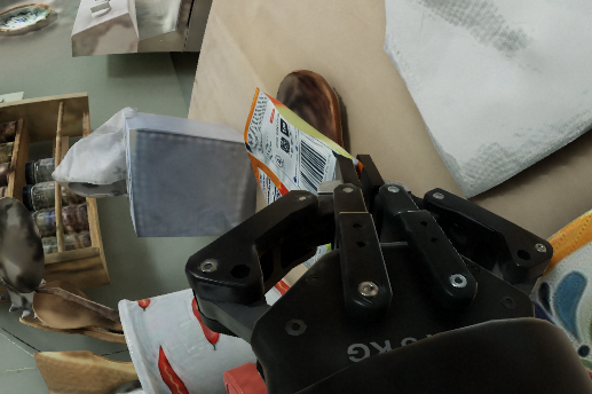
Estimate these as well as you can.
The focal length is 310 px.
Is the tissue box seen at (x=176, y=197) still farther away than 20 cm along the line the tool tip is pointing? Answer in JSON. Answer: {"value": false}
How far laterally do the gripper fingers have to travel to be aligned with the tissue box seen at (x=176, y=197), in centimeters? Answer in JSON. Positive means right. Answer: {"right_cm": -15.2}
